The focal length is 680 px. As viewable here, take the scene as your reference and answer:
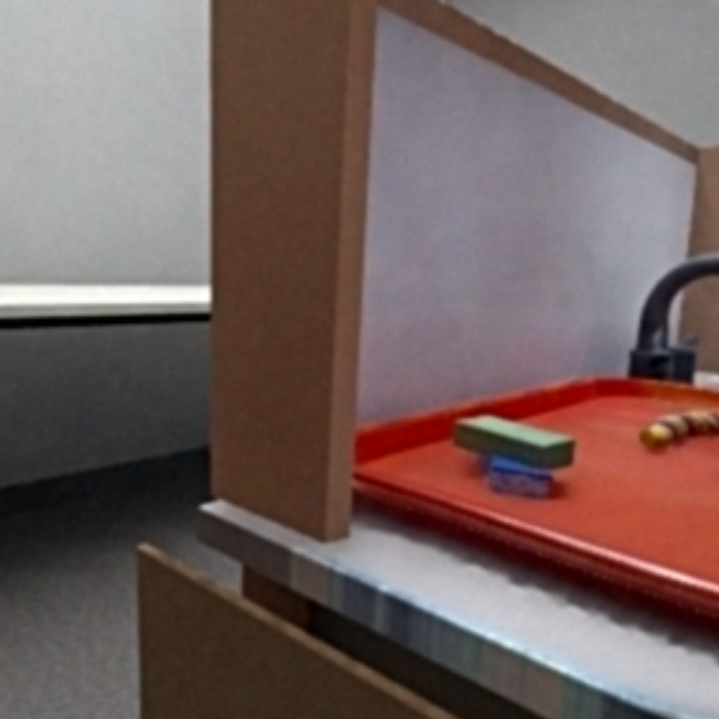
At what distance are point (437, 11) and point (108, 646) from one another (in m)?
1.51

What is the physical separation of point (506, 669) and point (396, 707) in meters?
0.04

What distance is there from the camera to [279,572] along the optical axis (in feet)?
0.93

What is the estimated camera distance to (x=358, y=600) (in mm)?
252

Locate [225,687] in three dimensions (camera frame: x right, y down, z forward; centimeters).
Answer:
(-5.4, 13.7, 28.2)

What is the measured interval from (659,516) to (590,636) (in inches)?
4.45

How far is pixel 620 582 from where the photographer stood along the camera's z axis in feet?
0.79

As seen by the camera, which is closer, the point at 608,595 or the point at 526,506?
the point at 608,595

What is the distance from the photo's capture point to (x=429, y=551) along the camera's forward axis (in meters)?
0.28

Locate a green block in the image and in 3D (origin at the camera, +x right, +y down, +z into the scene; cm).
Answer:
[539, 455], at (9.0, 4.8, 32.8)

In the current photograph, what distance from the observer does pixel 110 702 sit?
4.335 feet

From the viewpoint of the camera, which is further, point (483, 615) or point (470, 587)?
point (470, 587)

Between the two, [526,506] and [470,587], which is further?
[526,506]

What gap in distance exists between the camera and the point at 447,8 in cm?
41.5

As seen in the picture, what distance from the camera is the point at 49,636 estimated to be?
1552mm

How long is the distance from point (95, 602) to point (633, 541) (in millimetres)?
1699

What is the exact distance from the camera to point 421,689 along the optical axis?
267mm

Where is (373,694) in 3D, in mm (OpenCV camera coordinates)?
(6, 112, 221)
